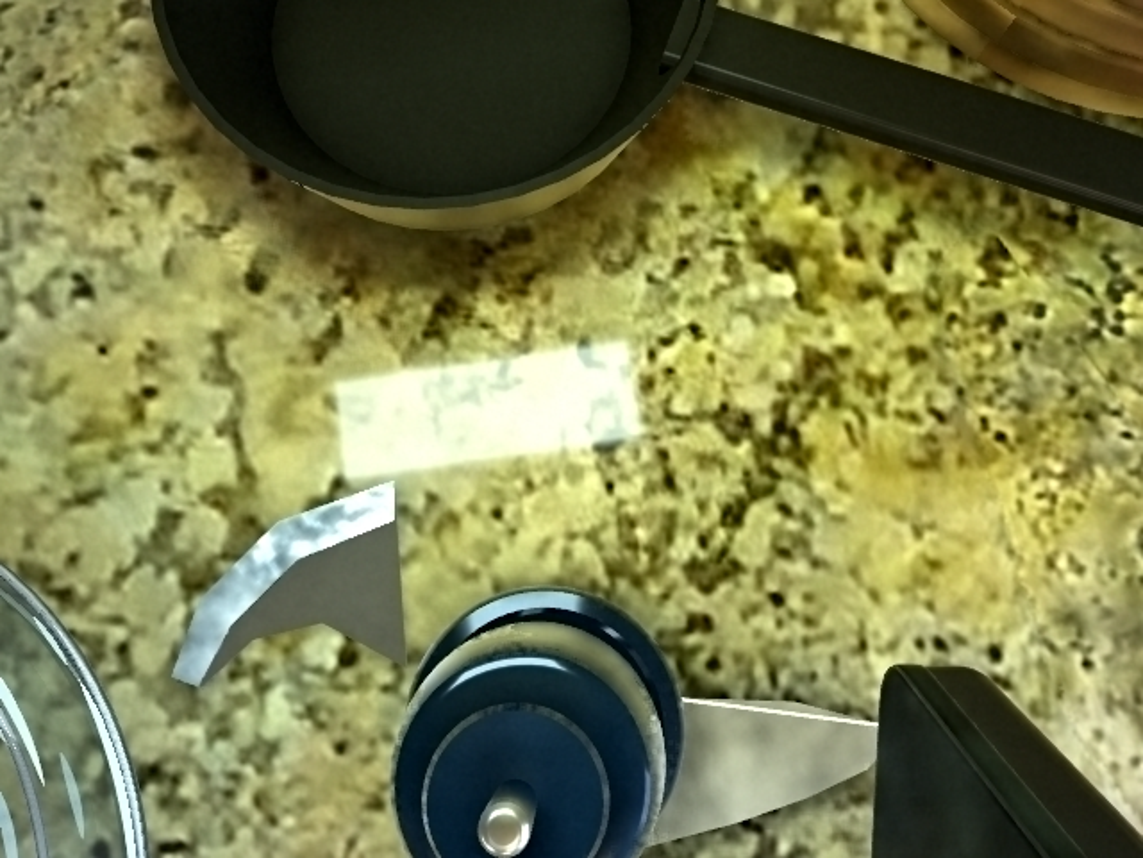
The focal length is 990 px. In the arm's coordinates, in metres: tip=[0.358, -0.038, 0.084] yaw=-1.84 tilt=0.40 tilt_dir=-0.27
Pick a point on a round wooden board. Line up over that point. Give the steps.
Round wooden board: at (1076, 58)
Where the gripper would land: (480, 738)
Offset right in the picture ≈ 0.143 m
Offset up in the picture ≈ 0.164 m
Picture right, in the arm's axes = (cos(yaw), sin(yaw)) = (cos(-1.84), sin(-1.84)) = (-0.266, -0.964)
Picture up, in the arm's axes = (-sin(yaw), cos(yaw)) = (0.964, -0.266)
Move = offset right * picture right + offset up * picture up = 0.143 * (-0.266, -0.964) + 0.164 * (0.964, -0.266) = (0.120, -0.181) m
New position = tip + move = (0.358, -0.038) + (0.120, -0.181) = (0.478, -0.219) m
Length of the move = sqrt(0.120^2 + (-0.181)^2) = 0.217 m
Lined up before moving (within 0.02 m)? 0.217 >= 0.02, so no
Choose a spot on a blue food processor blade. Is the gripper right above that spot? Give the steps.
Blue food processor blade: at (559, 669)
Where the gripper would land: (480, 738)
Offset right in the picture ≈ 0.008 m
Offset up in the picture ≈ 0.007 m
Picture right, in the arm's axes = (cos(yaw), sin(yaw)) = (cos(-1.84), sin(-1.84)) = (-0.266, -0.964)
Picture up, in the arm's axes = (-sin(yaw), cos(yaw)) = (0.964, -0.266)
Move = offset right * picture right + offset up * picture up = 0.008 * (-0.266, -0.964) + 0.007 * (0.964, -0.266) = (0.005, -0.010) m
New position = tip + move = (0.358, -0.038) + (0.005, -0.010) = (0.363, -0.048) m
Length of the move = sqrt(0.005^2 + (-0.010)^2) = 0.011 m
Lined up (within 0.02 m)? 0.011 < 0.02, so yes
